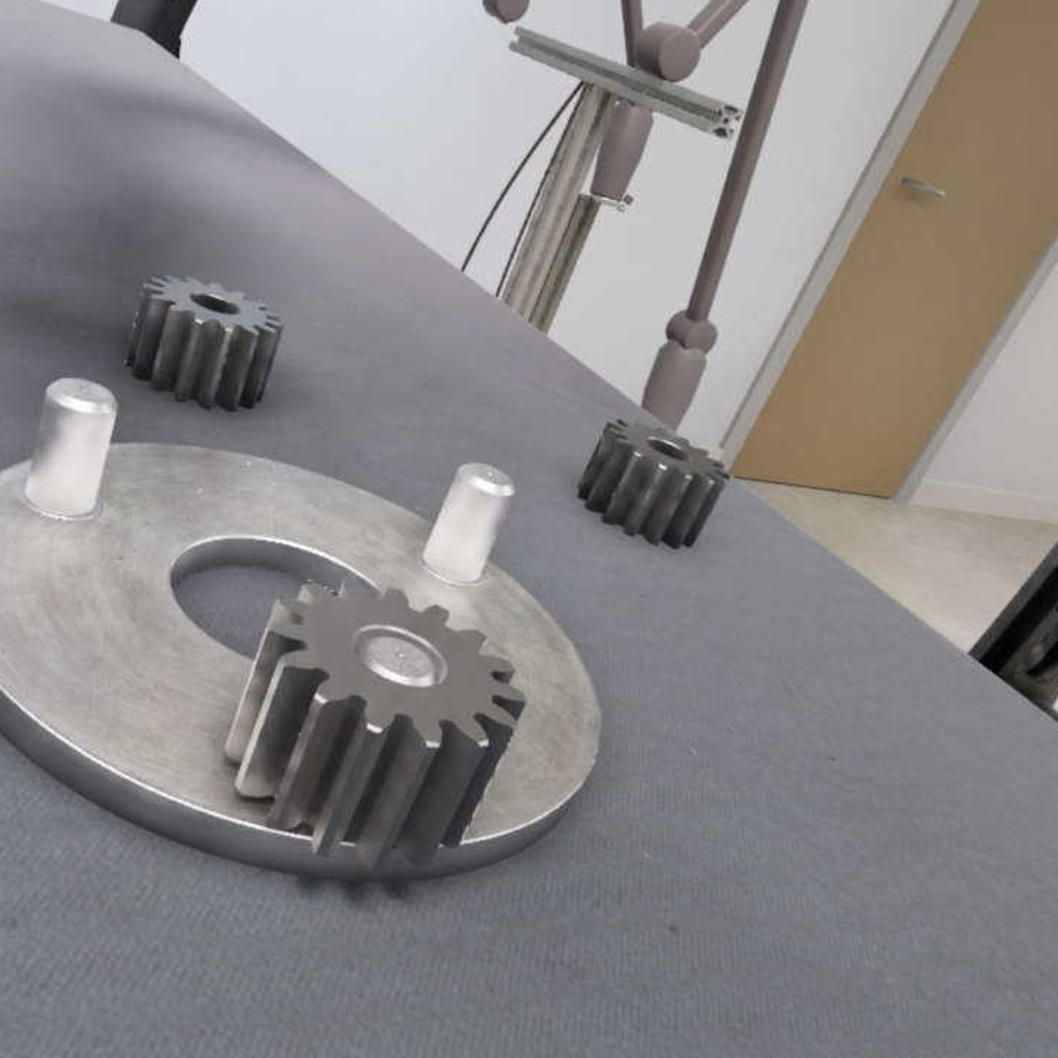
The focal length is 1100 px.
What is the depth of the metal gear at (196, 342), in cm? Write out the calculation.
True size ~ 4.2 cm
Endpoints: (134, 326), (271, 362)
Size in the image = sqrt((271 - 134)**2 + (362 - 326)**2) = 142 px
Distance from the camera = focal length * true size / size in the image = 1100 * 4.2 / 142 = 32.5 cm
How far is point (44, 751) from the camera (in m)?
0.172
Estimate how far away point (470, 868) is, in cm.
18.5
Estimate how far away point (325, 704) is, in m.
0.154
